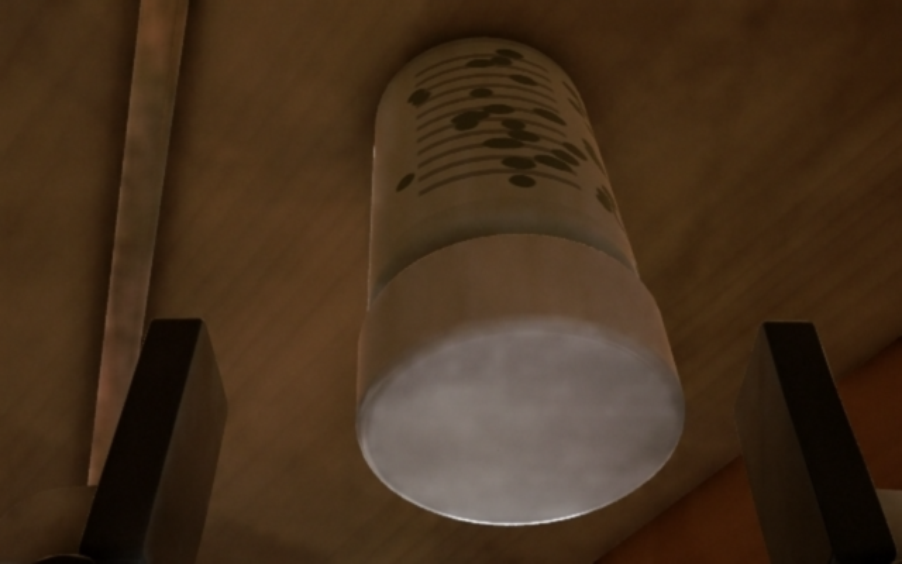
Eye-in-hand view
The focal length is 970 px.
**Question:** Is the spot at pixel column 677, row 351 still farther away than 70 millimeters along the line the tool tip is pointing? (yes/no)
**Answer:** no

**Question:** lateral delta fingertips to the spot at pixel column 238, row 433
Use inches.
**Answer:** left by 2.2 inches

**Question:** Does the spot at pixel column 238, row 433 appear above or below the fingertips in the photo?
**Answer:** below

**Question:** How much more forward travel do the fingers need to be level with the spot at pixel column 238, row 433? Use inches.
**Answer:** approximately 1.5 inches

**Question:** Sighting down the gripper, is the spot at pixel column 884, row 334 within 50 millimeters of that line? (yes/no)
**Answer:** no

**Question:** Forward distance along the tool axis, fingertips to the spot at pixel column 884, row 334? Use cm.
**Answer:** approximately 4.4 centimeters

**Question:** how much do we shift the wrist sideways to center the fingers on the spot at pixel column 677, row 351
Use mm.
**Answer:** right by 47 millimeters

